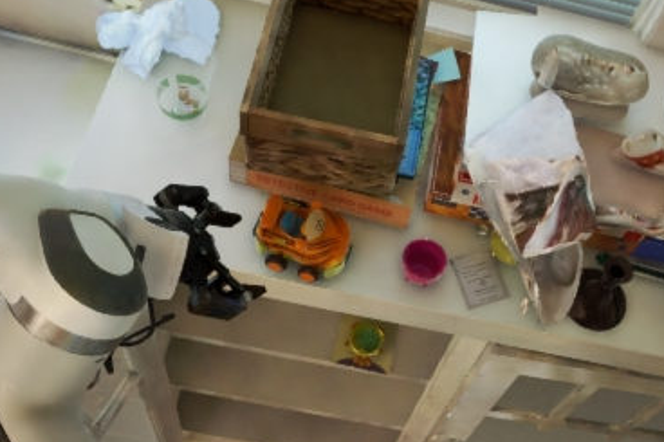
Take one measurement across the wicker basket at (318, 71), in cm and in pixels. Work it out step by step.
True size ≈ 19.3 cm
Edges: (258, 48), (416, 79)
Size in the image = √((416 - 258)² + (79 - 48)²) = 161 px
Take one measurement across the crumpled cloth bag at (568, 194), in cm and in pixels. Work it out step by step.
True size ≈ 24.4 cm
Edges: (501, 238), (662, 135)
Size in the image = √((662 - 501)² + (238 - 135)²) = 191 px
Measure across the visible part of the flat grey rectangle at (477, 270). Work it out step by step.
True size ≈ 7.6 cm
Edges: (471, 252), (489, 302)
Size in the image = √((489 - 471)² + (302 - 252)²) = 53 px
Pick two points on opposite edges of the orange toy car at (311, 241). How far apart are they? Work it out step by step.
True size ≈ 12.5 cm
Edges: (256, 223), (350, 254)
Size in the image = √((350 - 256)² + (254 - 223)²) = 99 px
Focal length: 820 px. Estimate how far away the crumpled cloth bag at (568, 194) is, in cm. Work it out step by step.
Distance = focal length · true size / size in the image = 820 · 24.4 / 191 = 104.8 cm
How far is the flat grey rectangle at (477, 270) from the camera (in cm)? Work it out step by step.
Distance = focal length · true size / size in the image = 820 · 7.6 / 53 = 117.6 cm
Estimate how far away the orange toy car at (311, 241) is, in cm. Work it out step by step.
Distance = focal length · true size / size in the image = 820 · 12.5 / 99 = 103.5 cm
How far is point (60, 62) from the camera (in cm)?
138.2
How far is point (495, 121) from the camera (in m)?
1.077
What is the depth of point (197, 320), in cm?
141.2
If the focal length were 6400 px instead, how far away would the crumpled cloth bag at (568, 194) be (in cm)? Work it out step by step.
Distance = focal length · true size / size in the image = 6400 · 24.4 / 191 = 817.6 cm
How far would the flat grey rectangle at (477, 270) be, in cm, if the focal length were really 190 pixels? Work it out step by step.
Distance = focal length · true size / size in the image = 190 · 7.6 / 53 = 27.2 cm
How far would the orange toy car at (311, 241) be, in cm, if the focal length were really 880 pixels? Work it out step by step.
Distance = focal length · true size / size in the image = 880 · 12.5 / 99 = 111.1 cm
